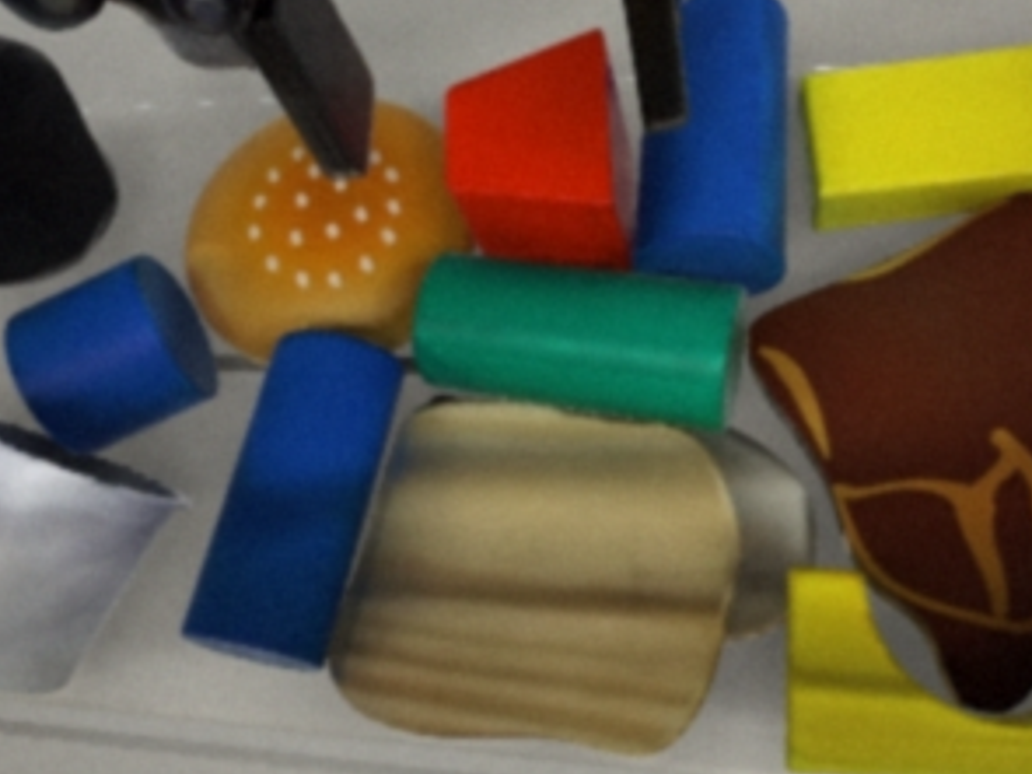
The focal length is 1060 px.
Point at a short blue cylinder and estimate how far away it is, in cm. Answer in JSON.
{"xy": [113, 372], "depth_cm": 21.3}
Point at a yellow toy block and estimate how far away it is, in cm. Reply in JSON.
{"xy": [932, 117], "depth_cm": 20.8}
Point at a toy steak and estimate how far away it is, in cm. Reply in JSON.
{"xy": [935, 474], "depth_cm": 18.7}
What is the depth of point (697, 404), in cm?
19.0
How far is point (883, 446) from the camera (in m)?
0.191
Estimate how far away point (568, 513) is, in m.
0.196
